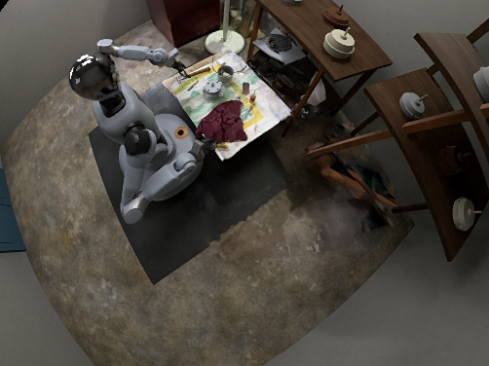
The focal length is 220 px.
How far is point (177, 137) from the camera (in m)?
1.34
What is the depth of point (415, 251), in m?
1.50
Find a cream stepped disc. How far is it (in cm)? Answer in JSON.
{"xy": [335, 42], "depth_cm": 83.3}
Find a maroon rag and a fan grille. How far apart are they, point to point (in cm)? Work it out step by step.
Maroon rag: at (227, 124), depth ≈ 127.1 cm
Fan grille: at (276, 45), depth ≈ 134.3 cm
Offset in the image plane ≈ 74.7 cm
Depth offset = 134.3 - 127.1 = 7.2 cm
Distance = sqrt(offset in the image plane^2 + depth offset^2) = sqrt(74.7^2 + 7.2^2) = 75.0 cm
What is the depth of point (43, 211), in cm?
135.5
